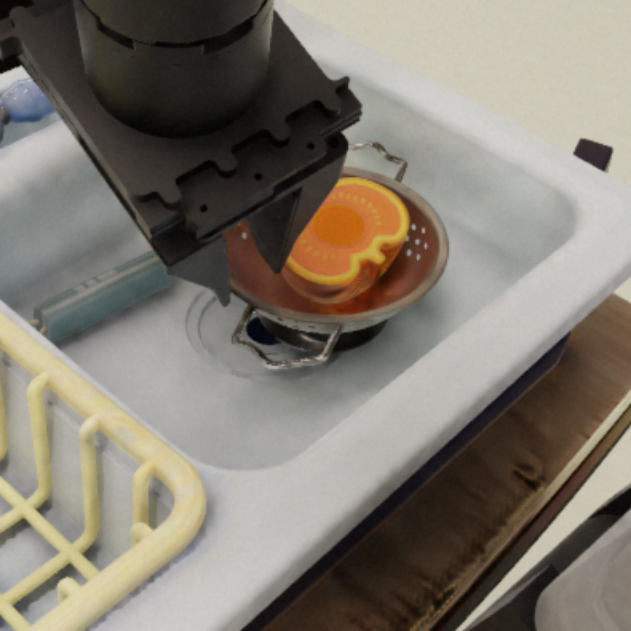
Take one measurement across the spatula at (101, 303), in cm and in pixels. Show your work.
Real size ≈ 1.7 cm
Opposite edges: (89, 279), (108, 317)
Apparent size = √((108 − 89)² + (317 − 279)²) = 42 px
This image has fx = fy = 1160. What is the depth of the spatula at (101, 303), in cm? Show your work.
Distance = focal length × real size ÷ apparent size = 1160 × 1.7 ÷ 42 = 47.0 cm
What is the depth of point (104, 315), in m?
0.476
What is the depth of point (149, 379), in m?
0.460
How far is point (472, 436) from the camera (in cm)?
46.6
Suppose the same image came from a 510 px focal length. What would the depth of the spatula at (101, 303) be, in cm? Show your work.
Distance = focal length × real size ÷ apparent size = 510 × 1.7 ÷ 42 = 20.6 cm
